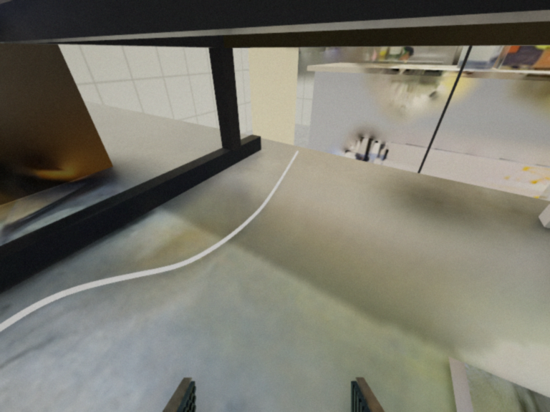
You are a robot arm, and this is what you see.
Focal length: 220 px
### What's the horizontal offset of the white cable at 87,286 from the tool tip in this view, in mm? Number only. Use signs: + is left.
142

### Could you tell me how far to the left or right the spot at 29,119 is from the fingers, in mm? Number only. Use signs: + is left.
337

### Estimate how far the spot at 341,33 sits to the left or right of the gripper tips. [mm] Number only. Positive means left.
-73

### Q: how far are the fingertips from the spot at 86,225, in mm? Number only.
244

